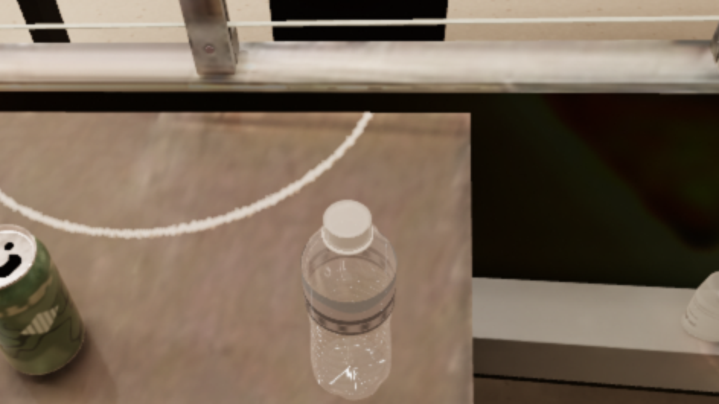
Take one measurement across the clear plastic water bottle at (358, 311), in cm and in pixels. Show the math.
Actual size ≈ 5.6 cm
Edges: (307, 313), (392, 310)
Size in the image = √((392 - 307)² + (313 - 310)²) = 85 px
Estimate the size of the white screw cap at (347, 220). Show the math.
Actual size ≈ 3.2 cm
Edges: (347, 200), (347, 251)
Size in the image = 251 - 200 = 51 px
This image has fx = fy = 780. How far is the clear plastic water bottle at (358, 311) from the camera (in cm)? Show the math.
Distance = focal length × actual size / size in the image = 780 × 5.6 / 85 = 51.4 cm
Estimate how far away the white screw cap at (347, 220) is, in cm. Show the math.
Distance = focal length × actual size / size in the image = 780 × 3.2 / 51 = 48.9 cm
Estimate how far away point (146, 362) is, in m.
0.625
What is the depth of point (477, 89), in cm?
88.1
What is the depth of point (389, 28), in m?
1.595
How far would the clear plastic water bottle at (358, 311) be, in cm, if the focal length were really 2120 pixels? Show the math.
Distance = focal length × actual size / size in the image = 2120 × 5.6 / 85 = 139.7 cm
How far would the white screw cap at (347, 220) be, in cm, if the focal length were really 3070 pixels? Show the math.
Distance = focal length × actual size / size in the image = 3070 × 3.2 / 51 = 192.6 cm
